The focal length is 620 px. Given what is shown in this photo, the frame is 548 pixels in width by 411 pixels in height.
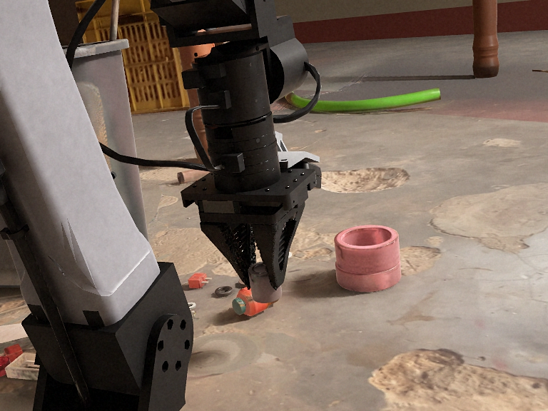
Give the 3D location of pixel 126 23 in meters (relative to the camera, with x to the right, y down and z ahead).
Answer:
(-0.498, -0.614, 2.085)

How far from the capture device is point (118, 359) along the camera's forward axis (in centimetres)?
32.9

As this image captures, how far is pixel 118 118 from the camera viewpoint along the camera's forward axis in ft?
2.394

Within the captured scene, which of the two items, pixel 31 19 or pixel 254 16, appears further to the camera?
pixel 254 16

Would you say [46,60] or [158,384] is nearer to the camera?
[46,60]

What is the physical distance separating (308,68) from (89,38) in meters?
1.783

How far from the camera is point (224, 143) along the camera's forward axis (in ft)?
1.604

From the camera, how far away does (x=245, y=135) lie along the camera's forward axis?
1.592 feet

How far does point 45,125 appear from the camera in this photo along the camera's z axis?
287 millimetres

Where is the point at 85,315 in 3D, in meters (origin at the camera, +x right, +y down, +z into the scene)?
(-0.099, 0.058, 0.325)

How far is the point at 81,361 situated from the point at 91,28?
6.522 feet

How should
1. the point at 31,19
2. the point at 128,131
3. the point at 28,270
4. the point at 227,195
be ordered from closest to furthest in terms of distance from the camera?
the point at 31,19 < the point at 28,270 < the point at 227,195 < the point at 128,131

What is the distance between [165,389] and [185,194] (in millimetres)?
206

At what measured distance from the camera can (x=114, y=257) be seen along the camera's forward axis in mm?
326

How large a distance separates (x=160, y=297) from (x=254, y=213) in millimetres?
160

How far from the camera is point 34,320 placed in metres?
0.344

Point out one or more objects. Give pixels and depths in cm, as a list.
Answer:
- green hose (383, 105): 160.6 cm
- pink hollow cylinder (358, 256): 64.8 cm

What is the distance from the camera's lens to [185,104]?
2.118m
